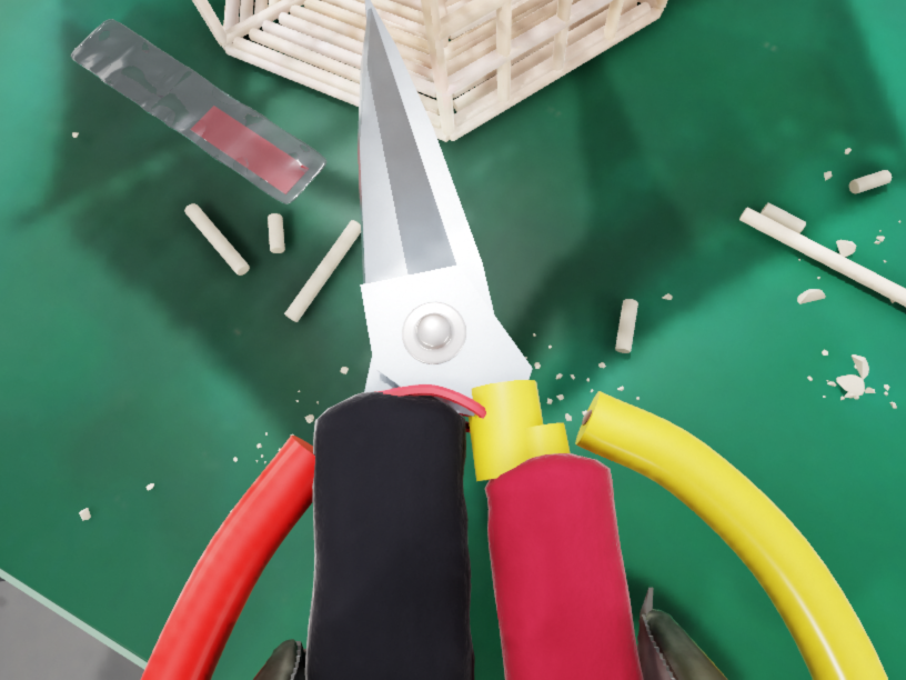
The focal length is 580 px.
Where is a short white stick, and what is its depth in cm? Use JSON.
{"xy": [308, 292], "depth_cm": 18.0}
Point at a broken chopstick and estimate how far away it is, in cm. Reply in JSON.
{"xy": [213, 237], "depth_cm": 18.7}
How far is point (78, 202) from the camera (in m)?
0.20
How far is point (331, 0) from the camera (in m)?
0.21
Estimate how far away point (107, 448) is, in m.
0.17
